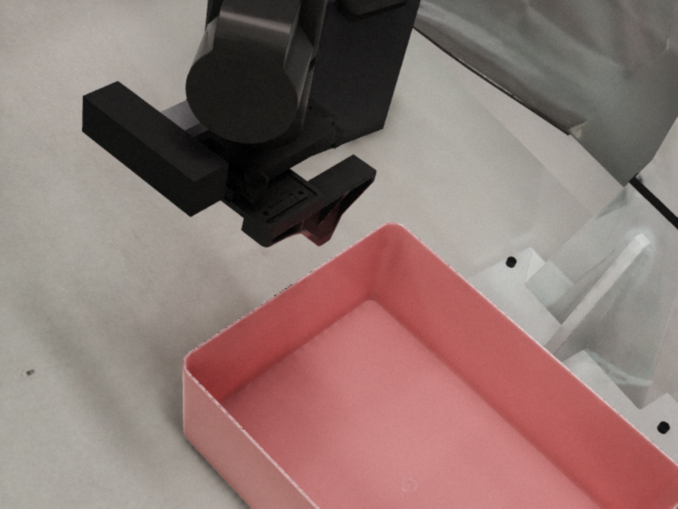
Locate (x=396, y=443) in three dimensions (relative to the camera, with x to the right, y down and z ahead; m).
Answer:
(0.048, 0.156, 0.880)

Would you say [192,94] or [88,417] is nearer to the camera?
[192,94]

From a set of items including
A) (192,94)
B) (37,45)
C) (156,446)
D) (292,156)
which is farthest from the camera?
(37,45)

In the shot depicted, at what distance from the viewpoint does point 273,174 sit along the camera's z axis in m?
0.63

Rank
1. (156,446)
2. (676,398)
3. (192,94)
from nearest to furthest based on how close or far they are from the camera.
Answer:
(192,94), (156,446), (676,398)

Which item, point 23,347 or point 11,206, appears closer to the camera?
point 23,347

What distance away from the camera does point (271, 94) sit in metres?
0.53

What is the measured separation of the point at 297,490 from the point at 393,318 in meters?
0.27

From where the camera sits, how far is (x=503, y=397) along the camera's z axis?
90.2 cm

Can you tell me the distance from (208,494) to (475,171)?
458 millimetres

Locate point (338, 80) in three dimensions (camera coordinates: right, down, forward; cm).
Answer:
(0.0, -16.4, 100.4)

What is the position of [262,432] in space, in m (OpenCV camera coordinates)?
(-0.062, 0.145, 0.864)

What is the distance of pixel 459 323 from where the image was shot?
0.90 meters

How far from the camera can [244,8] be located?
510 mm

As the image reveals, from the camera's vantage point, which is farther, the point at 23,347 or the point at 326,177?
the point at 23,347

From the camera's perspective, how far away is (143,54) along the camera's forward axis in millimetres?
1125

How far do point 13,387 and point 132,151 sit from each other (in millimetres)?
351

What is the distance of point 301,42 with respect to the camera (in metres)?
0.54

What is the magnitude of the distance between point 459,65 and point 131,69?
1.203 feet

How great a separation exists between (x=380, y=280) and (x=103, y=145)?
40.1 centimetres

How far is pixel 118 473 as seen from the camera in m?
0.82

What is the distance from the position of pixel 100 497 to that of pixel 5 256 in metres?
0.25

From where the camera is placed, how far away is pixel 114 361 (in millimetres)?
883
